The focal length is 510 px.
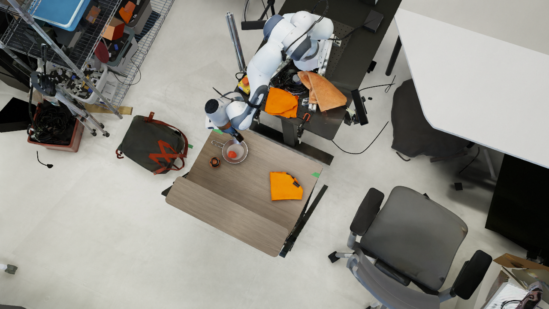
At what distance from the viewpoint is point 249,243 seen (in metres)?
2.484

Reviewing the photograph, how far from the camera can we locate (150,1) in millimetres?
3862

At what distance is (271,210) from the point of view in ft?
8.698

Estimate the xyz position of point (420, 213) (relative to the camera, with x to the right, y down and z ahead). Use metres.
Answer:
(0.790, 0.318, 2.792)

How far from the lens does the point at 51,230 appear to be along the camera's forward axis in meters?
3.408

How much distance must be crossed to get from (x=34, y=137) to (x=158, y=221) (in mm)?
939

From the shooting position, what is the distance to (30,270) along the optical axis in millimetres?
3342

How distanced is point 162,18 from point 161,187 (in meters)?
1.285

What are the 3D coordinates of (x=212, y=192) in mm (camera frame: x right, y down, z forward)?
(-308, 191, 2560)

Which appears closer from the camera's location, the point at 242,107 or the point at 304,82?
the point at 242,107

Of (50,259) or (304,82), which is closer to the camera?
(304,82)

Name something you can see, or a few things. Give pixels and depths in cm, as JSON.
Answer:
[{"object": "steel frying pan", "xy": [242, 149], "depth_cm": 275.1}, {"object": "light orange cloth", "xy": [328, 99], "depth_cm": 267.9}, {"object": "grey office chair", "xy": [406, 255], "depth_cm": 272.9}, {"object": "black cable coil", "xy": [297, 87], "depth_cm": 272.5}, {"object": "bag", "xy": [161, 152], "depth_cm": 336.3}]

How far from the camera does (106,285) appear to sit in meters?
3.289

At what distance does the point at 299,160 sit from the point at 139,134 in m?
1.235

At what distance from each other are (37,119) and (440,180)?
266.0cm

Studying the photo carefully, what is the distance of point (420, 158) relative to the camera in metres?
3.385

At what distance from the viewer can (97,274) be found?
331.0 cm

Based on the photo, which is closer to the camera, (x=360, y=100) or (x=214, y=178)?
(x=360, y=100)
